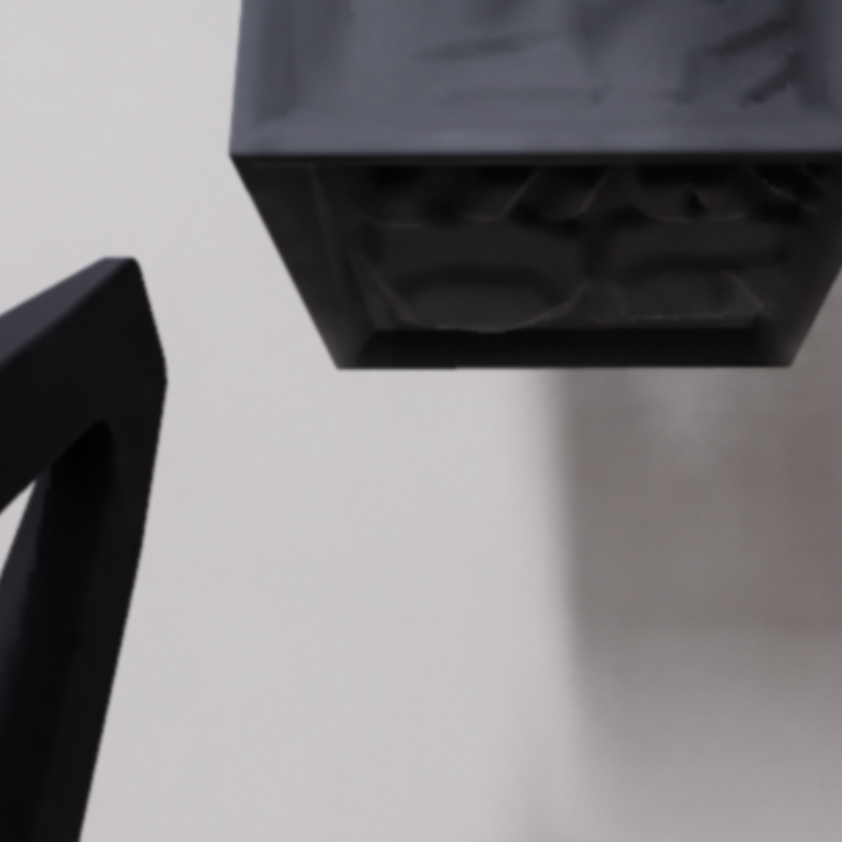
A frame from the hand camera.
Prompt: What is the lateral distance, with direction, from the gripper tips to the point at (153, 733)?
Response: 7.7cm to the left.

Prompt: how much further does the gripper need to advance to be level with the point at (153, 733)
Response: Approx. 4.7cm.

Prompt: how much further does the gripper need to advance to be level with the point at (308, 832)
Response: Approx. 3.2cm.

Prompt: Work out how far left or right the point at (308, 832) is from the claw.
Response: 4.7cm to the left.

